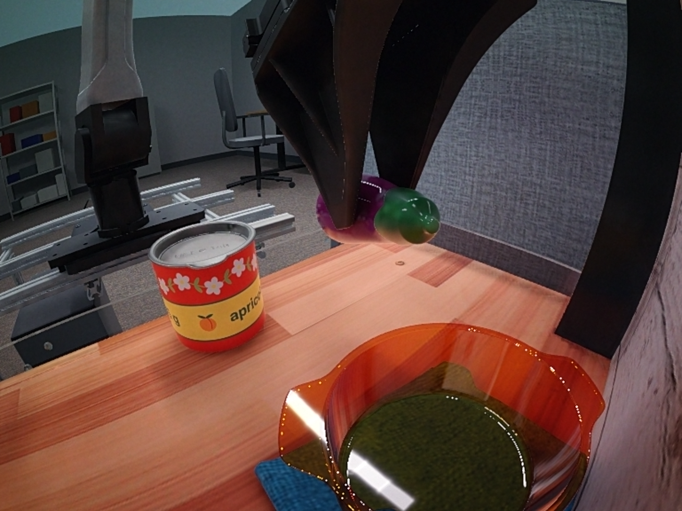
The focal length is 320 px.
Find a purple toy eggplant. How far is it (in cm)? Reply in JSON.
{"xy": [373, 221], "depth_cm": 12.7}
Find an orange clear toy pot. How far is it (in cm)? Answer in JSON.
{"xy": [487, 454], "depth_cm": 9.5}
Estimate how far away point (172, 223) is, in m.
0.321
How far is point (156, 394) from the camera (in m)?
0.134
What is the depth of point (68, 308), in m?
0.338
